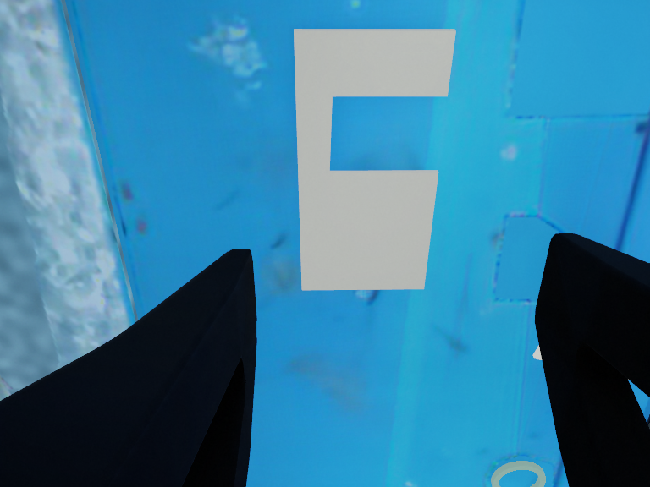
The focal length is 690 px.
tool tip to the light grey angular plate at column 349, row 228 along axis (millimetres)	9
lateral correction for the light grey angular plate at column 349, row 228 (millimetres)	left: 6
side offset from the jaws to the surface at column 527, row 235 (millimetres)	right: 20
the beige ring at column 540, row 480 distance (gripper tips) (millimetres)	62
the surface at column 256, row 470 fingertip range (millimetres)	58
